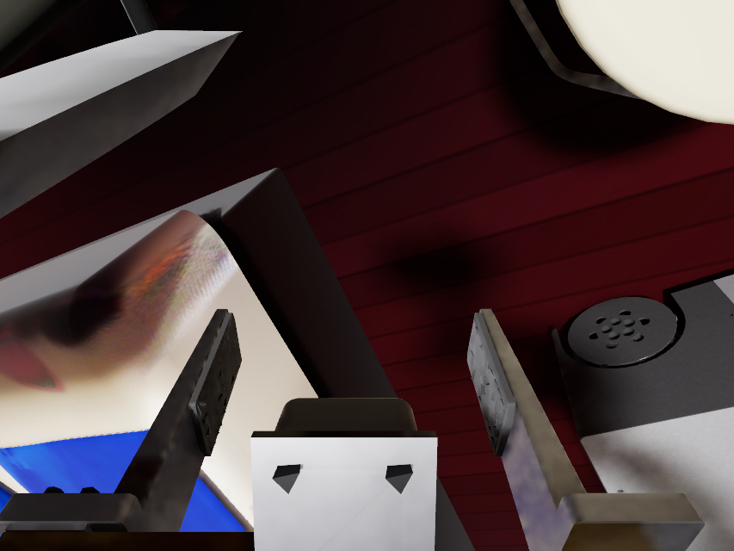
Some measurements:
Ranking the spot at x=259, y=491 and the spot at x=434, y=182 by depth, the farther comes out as the spot at x=434, y=182.
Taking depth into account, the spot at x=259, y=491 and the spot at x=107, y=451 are 54 cm apart.
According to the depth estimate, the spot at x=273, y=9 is 74 cm from the camera.
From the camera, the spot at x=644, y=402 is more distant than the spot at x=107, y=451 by 18 cm.
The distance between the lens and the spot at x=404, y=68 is 75 cm.
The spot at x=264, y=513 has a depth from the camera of 7 cm.
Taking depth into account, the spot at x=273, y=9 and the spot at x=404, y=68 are 24 cm apart.
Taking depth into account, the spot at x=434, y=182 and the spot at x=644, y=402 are 50 cm apart.
